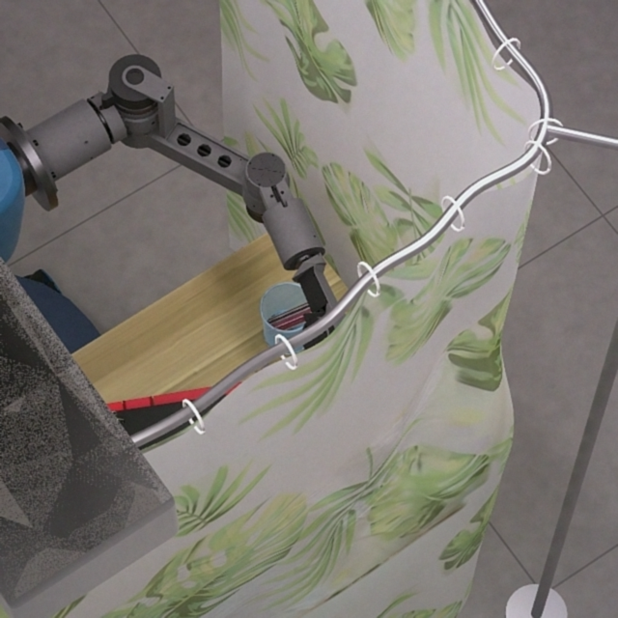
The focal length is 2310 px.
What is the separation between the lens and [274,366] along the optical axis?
2743 mm

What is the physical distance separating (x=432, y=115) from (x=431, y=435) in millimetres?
538

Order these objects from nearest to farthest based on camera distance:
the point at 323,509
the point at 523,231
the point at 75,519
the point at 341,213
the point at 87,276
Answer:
the point at 75,519 → the point at 523,231 → the point at 323,509 → the point at 341,213 → the point at 87,276

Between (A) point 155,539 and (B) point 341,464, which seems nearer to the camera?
(A) point 155,539

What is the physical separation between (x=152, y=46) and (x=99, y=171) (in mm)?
325

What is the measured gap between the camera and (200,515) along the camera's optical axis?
9.817 ft

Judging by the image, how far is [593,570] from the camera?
179.05 inches

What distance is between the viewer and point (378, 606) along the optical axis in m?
3.99

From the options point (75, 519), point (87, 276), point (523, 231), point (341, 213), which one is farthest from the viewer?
point (87, 276)

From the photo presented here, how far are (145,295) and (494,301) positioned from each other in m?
1.68

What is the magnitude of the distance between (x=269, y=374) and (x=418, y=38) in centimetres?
62.5

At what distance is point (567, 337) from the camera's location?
4.76 m

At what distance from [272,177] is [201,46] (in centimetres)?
141.3

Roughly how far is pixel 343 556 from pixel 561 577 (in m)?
1.02

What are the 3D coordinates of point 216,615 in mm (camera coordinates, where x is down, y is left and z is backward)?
(457, 138, -3449)

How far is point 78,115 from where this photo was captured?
3673 millimetres

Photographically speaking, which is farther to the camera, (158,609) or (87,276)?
(87,276)

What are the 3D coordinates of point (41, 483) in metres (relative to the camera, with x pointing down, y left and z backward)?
(0.138, 0.213, -1.835)

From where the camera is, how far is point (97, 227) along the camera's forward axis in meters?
4.86

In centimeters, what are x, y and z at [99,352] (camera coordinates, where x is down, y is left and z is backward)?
(7.5, 35.6, -393.5)

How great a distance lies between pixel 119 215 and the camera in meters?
4.88

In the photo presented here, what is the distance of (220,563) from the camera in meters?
3.19
